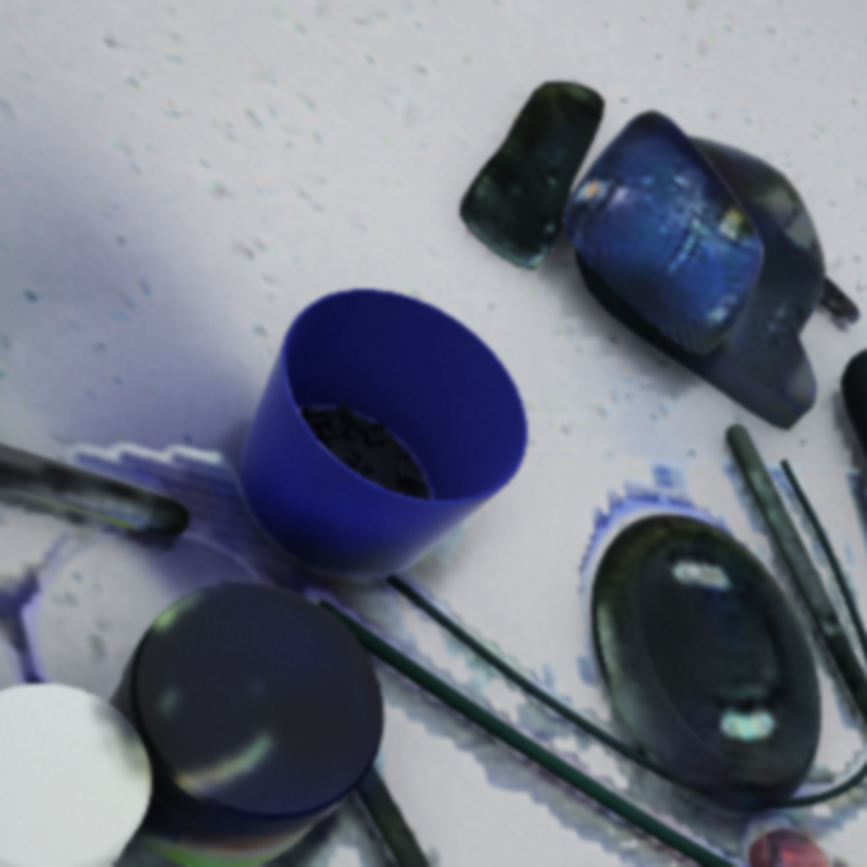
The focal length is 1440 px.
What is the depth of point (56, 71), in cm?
42.1
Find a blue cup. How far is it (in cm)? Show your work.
Location: (384, 420)
Endpoints: (267, 534), (472, 329)
Apparent size = √((472 - 267)² + (534 - 329)²) = 290 px
Real size ≈ 7.5 cm
Depth = focal length × real size / apparent size = 1440 × 7.5 / 290 = 37.2 cm
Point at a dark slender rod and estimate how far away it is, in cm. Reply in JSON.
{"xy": [155, 516], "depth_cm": 34.0}
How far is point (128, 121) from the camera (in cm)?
42.4
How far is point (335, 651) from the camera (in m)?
0.315
